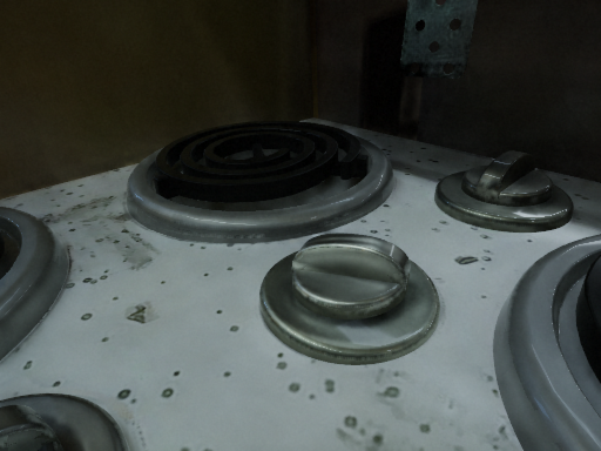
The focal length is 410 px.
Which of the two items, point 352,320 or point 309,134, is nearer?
point 352,320

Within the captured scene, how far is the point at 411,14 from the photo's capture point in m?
0.167

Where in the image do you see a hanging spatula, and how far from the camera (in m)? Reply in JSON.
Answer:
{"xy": [460, 41], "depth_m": 0.158}

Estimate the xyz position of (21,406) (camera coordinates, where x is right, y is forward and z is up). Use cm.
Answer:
(-5.3, 7.8, -3.4)

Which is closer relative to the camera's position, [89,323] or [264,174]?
[89,323]

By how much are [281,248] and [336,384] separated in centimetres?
6.5

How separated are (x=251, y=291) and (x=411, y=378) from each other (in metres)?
0.056

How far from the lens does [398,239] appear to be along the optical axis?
6.11 inches

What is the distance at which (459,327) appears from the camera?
4.42 inches

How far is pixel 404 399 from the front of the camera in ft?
0.304

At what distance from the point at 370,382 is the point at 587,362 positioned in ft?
0.160

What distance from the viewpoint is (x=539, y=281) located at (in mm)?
110

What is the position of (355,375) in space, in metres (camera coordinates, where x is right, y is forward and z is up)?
(0.013, 0.100, -0.036)

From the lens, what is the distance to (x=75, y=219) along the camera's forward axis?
0.184 m

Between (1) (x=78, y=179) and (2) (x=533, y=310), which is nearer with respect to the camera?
(2) (x=533, y=310)

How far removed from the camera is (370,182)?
0.181 m

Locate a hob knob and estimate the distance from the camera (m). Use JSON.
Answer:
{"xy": [520, 189], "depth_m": 0.161}

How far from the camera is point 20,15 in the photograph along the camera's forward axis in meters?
0.191

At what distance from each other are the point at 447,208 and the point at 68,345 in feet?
0.470
